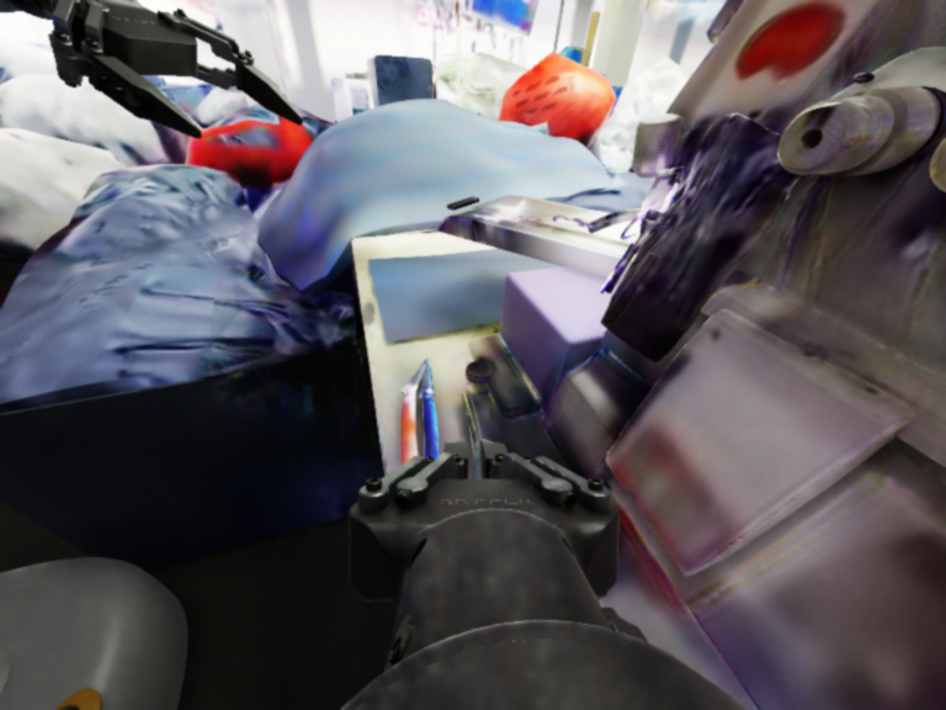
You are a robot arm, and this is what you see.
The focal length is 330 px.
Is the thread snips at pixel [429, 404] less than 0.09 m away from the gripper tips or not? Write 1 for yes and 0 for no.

1

